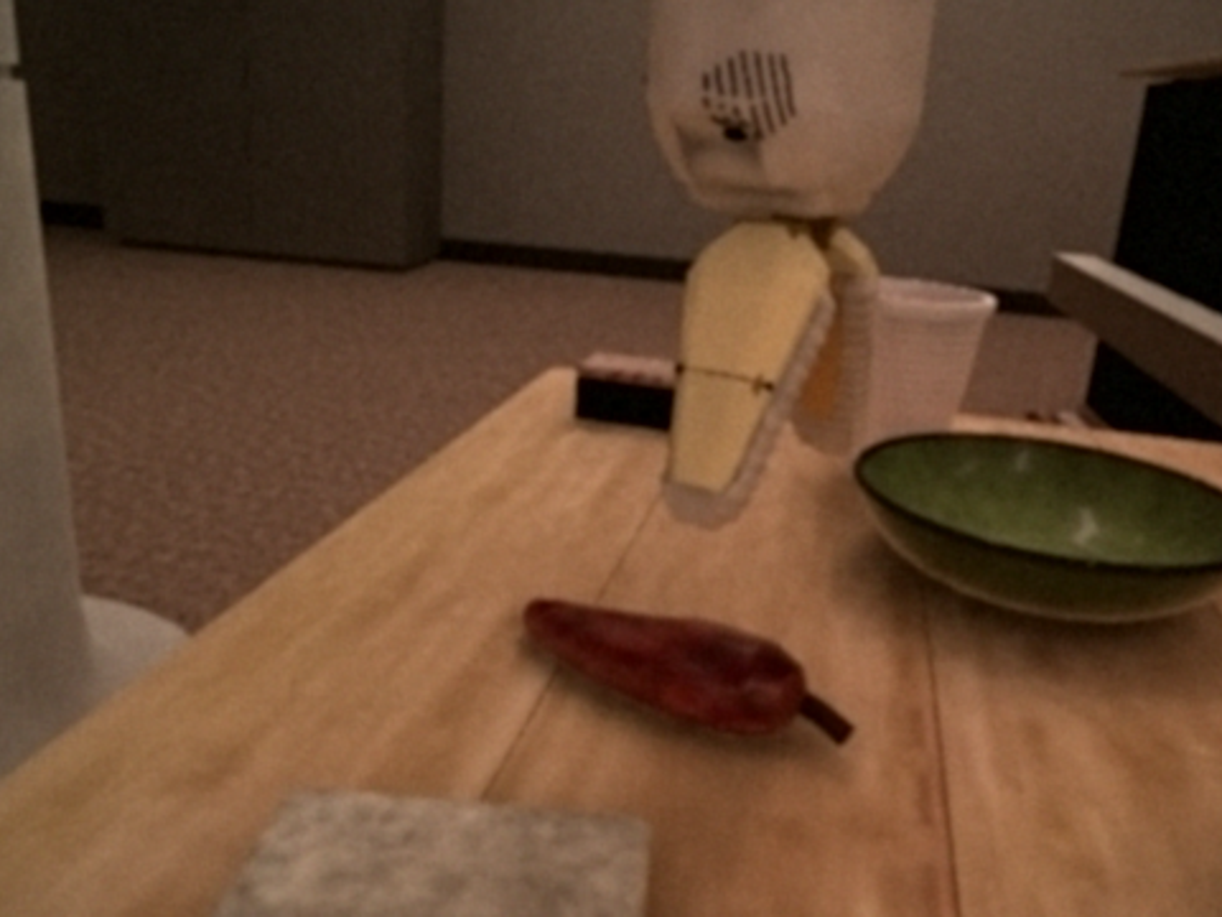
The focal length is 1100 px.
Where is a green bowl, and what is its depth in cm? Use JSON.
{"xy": [1011, 490], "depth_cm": 65.4}
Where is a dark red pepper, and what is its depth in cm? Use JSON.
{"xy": [617, 645], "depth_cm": 42.4}
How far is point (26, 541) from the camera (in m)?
0.628
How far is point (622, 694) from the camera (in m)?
0.423
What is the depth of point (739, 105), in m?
0.323
